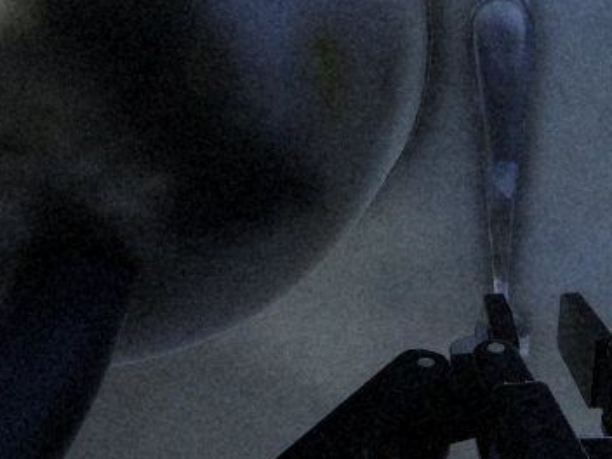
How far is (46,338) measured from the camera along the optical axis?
0.085 meters

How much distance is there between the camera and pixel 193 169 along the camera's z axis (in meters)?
0.097

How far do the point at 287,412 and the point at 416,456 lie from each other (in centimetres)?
15.9

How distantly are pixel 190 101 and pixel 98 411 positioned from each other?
0.208 m

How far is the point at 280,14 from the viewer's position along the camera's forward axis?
94 millimetres

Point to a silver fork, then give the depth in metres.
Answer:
[501, 96], 0.165 metres

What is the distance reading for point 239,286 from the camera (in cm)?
12.1

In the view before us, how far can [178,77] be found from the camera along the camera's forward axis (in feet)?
0.292

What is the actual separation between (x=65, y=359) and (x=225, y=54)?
5.4 centimetres

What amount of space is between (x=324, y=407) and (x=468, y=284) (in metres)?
0.108

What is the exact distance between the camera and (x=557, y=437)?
0.236 feet

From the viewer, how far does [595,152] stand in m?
0.162

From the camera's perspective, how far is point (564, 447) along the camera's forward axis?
0.227 ft

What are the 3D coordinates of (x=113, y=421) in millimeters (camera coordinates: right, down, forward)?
(-81, 90, 253)

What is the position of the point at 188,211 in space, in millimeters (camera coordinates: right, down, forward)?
(-19, -3, 101)
